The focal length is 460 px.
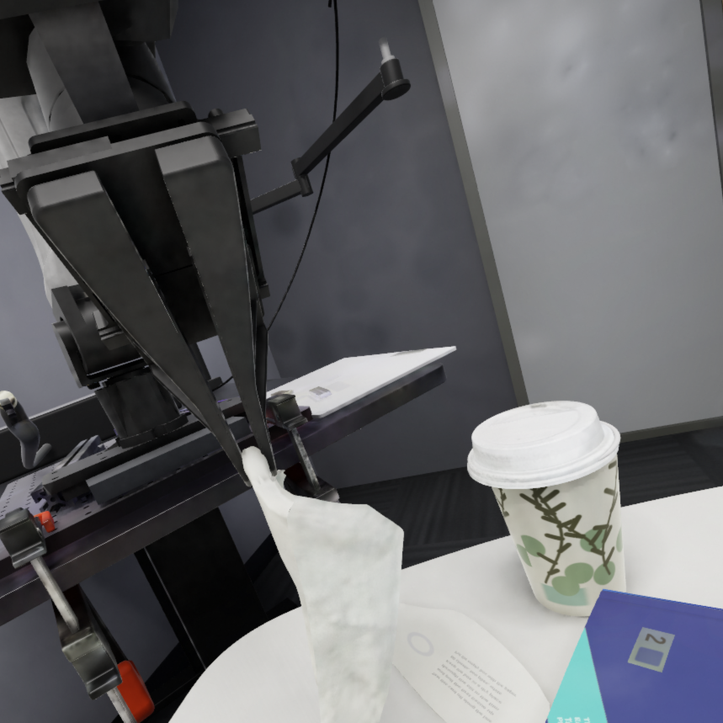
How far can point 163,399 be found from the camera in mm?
427

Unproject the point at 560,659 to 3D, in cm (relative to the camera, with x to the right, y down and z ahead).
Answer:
(12.0, 18.1, 25.8)

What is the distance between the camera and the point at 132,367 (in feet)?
1.382

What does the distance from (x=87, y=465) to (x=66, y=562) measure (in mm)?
112

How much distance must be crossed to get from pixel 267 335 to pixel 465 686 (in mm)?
238

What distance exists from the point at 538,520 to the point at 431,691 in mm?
125

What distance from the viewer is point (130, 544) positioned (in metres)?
0.316

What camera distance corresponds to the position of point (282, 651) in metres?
0.335

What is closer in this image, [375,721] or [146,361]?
[375,721]

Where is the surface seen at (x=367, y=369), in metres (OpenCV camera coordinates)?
(0.006, 0.015, 0.606)

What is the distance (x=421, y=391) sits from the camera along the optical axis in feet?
1.571

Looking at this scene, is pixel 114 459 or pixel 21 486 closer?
pixel 114 459

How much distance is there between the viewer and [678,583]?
0.289 meters

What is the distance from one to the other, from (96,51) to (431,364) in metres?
0.411

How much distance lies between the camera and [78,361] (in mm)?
388

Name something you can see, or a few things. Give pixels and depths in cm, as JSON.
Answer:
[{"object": "white board", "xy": [357, 374], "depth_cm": 59.5}, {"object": "white napkin", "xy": [317, 536], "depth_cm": 16.3}]

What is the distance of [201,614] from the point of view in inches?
17.62
